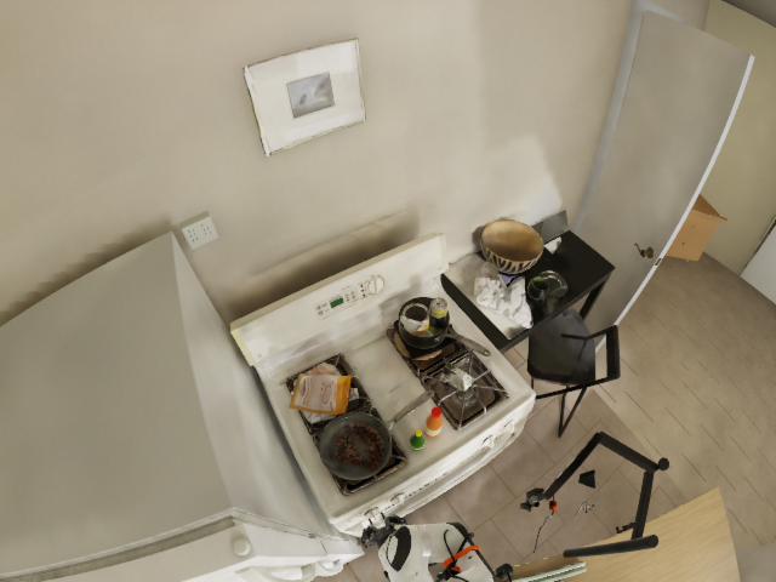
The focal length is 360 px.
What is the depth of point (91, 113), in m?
0.56
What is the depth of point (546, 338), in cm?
182.7
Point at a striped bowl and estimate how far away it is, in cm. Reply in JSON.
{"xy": [502, 237], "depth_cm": 176.4}
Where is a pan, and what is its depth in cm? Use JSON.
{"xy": [343, 421], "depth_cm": 101.6}
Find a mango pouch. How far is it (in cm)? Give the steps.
Pixel: (308, 388)
Endpoints: (319, 413), (320, 374)
Size in pixels = √((320 − 319)² + (413 − 374)²) = 39 px
True size ≈ 11.9 cm
Depth = focal length × true size / size in pixels = 360 × 11.9 / 39 = 109.8 cm
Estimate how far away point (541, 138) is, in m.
1.50
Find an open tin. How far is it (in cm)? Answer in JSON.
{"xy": [417, 319], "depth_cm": 120.1}
